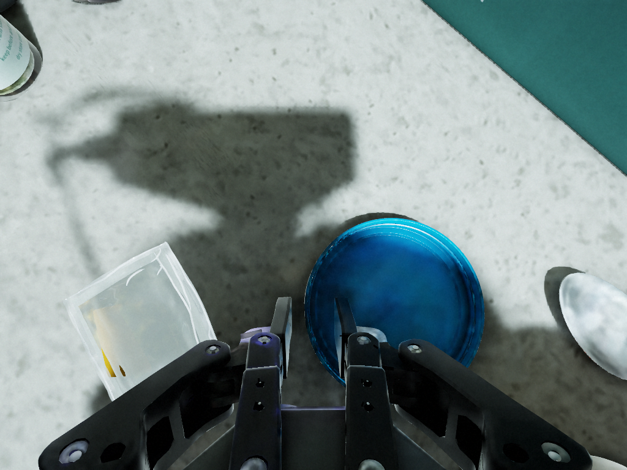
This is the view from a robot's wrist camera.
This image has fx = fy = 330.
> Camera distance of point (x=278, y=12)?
Approx. 22.2 cm.
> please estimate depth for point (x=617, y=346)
Approx. 18.4 cm.
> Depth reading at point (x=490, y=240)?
Approx. 19.6 cm.
